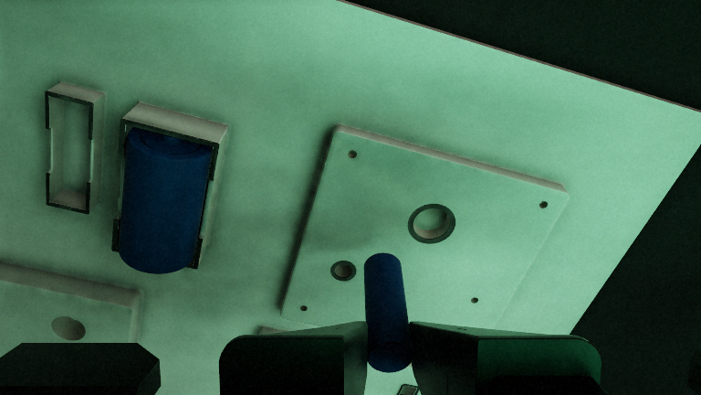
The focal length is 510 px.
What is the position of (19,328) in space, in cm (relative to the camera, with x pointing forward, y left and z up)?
(26.1, 17.0, -6.7)

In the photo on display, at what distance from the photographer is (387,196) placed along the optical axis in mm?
228

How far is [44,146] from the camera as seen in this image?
22.5 cm

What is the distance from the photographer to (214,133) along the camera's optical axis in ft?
0.688

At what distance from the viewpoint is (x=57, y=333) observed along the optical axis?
10.41 inches

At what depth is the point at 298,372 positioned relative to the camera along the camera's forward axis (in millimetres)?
117

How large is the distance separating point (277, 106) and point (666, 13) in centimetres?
16.3

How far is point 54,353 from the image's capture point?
107mm

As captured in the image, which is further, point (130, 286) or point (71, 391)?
point (130, 286)

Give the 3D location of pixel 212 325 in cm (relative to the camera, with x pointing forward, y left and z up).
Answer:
(27.9, 7.6, -7.0)

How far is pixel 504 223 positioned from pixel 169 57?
16.3 cm

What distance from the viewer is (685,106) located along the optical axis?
22.0 cm

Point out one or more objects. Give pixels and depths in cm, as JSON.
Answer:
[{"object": "blue cylinder", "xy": [381, 295], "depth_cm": 19.2}]

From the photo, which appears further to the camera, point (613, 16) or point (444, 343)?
point (613, 16)

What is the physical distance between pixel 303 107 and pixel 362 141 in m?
0.029

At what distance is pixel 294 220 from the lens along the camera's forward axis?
24.5 centimetres

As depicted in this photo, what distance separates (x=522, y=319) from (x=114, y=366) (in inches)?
8.99

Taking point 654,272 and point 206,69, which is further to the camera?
point 654,272
